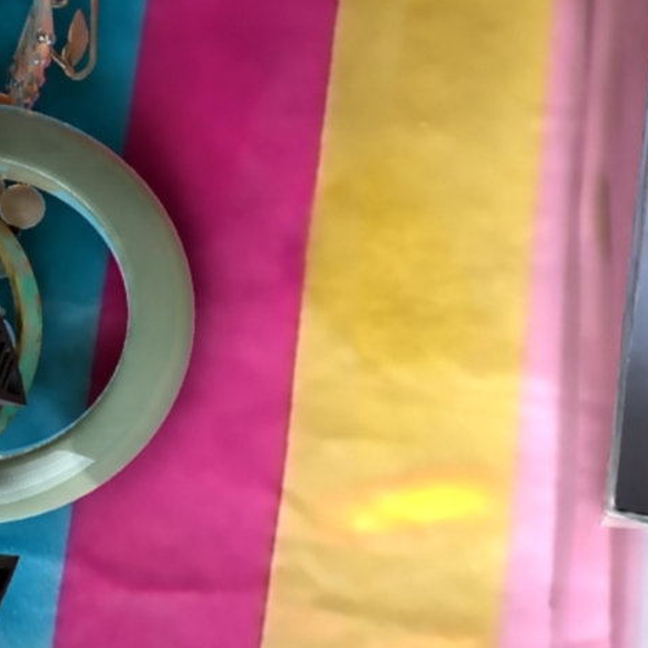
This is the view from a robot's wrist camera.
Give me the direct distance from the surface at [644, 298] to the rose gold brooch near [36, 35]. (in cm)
14 cm
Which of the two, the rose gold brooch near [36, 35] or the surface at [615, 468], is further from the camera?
the rose gold brooch near [36, 35]
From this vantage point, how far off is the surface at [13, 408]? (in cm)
20 cm
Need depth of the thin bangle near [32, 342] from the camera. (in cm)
20 cm
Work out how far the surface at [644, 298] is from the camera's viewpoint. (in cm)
19 cm
